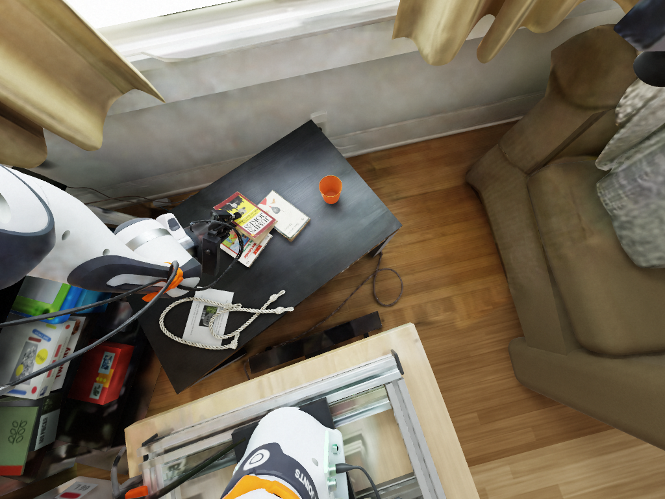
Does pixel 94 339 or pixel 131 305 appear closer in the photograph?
pixel 131 305

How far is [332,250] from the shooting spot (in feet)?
2.620

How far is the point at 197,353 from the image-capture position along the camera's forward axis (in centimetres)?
73.5

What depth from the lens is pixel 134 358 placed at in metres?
1.076

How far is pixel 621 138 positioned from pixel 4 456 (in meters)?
2.121

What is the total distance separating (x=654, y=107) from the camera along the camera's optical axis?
560 millimetres

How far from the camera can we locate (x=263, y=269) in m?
0.790

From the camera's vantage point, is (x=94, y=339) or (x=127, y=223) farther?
(x=94, y=339)

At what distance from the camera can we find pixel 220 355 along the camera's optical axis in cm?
73.3

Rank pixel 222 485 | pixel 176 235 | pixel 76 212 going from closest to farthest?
pixel 76 212, pixel 222 485, pixel 176 235

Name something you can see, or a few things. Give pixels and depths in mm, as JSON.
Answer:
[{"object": "white printed paper", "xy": [192, 327], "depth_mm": 751}, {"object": "book", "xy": [287, 222], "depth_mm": 805}, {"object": "orange cup", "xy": [334, 186], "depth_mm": 815}, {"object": "white rope", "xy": [234, 341], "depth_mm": 728}]

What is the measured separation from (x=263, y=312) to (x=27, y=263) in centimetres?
62.0

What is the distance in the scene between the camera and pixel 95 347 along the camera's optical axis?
1023mm

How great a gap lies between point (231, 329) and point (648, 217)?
4.178 ft

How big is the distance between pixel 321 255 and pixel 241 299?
0.301 metres

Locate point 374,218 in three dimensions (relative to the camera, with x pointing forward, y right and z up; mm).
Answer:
(820, 148, 109)

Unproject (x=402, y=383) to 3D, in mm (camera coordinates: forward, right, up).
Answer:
(417, 126, -241)

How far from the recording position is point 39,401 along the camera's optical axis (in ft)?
2.652
